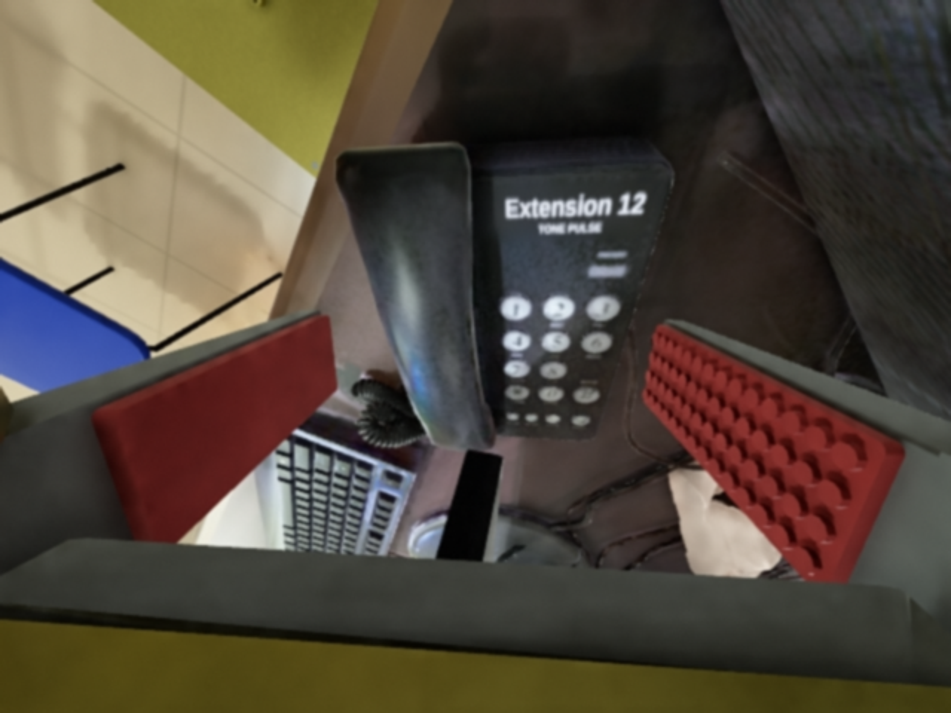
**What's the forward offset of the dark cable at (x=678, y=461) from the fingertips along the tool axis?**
Approx. 0.152 m

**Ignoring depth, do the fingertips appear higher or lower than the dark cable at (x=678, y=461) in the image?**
Higher

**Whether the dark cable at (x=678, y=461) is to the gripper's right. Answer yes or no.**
Yes

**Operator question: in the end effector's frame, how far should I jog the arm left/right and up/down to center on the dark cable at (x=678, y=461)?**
Right by 0.152 m / down by 0.140 m

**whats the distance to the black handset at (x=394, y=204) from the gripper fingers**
Approx. 0.067 m

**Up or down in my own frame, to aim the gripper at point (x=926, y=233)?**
Up

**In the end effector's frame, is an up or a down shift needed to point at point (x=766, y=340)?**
Down

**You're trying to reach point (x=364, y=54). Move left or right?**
Left

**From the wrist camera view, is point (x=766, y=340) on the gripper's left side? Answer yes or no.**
No

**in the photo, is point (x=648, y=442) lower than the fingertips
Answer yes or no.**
Yes

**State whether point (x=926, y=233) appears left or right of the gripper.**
Right

